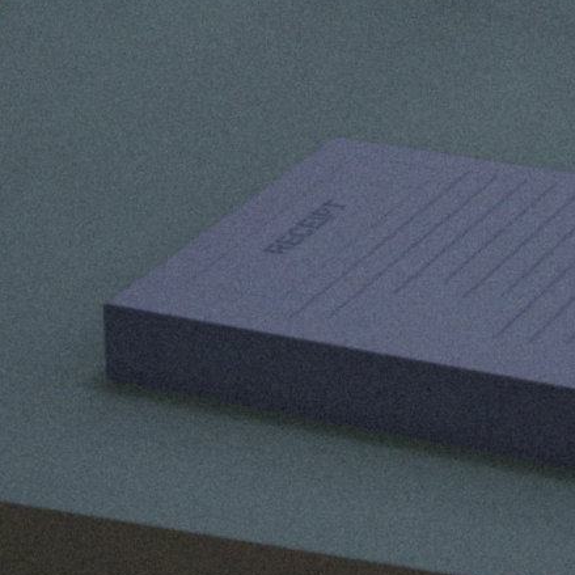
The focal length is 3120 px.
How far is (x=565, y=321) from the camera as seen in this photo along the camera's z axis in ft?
2.661

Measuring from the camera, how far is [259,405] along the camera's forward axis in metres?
0.816

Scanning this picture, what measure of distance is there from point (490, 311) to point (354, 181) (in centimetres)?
10.3

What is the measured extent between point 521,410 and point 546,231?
10.1 cm

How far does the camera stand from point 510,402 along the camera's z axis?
0.781 m

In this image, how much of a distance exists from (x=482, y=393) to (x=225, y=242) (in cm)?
11.2

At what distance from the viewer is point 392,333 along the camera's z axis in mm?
806

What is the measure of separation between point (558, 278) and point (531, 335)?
4.0 centimetres

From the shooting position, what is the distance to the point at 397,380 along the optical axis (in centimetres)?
79.4

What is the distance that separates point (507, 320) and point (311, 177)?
119 mm

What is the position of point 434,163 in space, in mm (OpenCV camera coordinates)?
(43, -37, 921)

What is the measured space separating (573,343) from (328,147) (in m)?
0.161

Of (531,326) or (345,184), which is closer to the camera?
(531,326)

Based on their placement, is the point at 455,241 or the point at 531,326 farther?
the point at 455,241

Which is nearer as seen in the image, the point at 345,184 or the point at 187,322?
the point at 187,322

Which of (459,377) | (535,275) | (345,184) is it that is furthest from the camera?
(345,184)

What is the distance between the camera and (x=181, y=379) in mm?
824

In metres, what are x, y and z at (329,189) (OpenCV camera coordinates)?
(0.012, -0.028, 0.903)

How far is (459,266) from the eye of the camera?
2.779 ft

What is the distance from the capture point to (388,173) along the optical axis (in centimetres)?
91.4

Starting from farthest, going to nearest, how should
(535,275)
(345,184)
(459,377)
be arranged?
(345,184)
(535,275)
(459,377)

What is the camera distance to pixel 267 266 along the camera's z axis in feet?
2.786

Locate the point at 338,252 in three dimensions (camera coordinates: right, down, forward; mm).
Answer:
(14, -10, 858)
